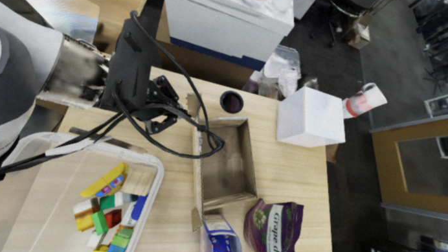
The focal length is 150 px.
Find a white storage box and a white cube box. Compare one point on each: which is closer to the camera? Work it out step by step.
White storage box: pixel (235, 41), depth ≈ 69.2 cm
White cube box: pixel (309, 109), depth ≈ 47.8 cm
Compare the depths: 47.8 < 69.2
Answer: white cube box
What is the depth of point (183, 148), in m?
0.479
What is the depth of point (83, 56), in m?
0.184
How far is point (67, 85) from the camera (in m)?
0.177
